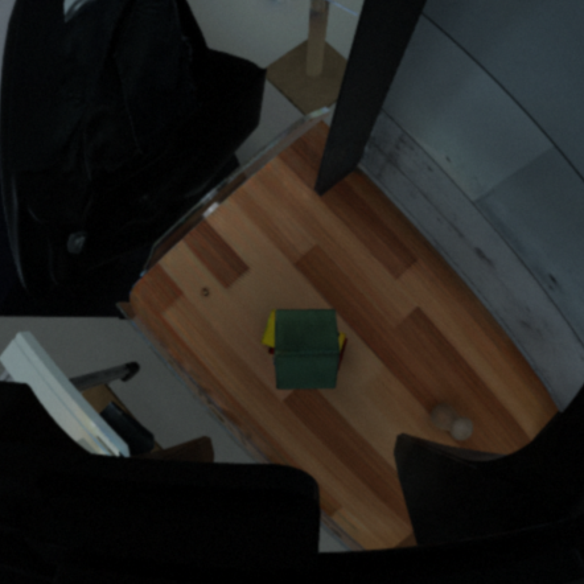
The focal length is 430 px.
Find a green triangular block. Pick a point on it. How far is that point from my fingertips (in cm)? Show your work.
Where the fingertips would meet: pixel (304, 445), depth ≈ 15.8 cm
Green triangular block: pixel (319, 341), depth ≈ 19.9 cm
Ahead = object depth - fingertip depth = 19.9 - 15.8 = 4.1 cm
Right of the fingertips ≈ 0.6 cm
Down from the fingertips ≈ -3.6 cm
Total distance = √(ahead² + right² + down²) = √(4.1² + 0.6² + (-3.6)²) = 5.5 cm
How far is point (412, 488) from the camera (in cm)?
13.4
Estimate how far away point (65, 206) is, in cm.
39.0
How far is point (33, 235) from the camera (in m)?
0.401
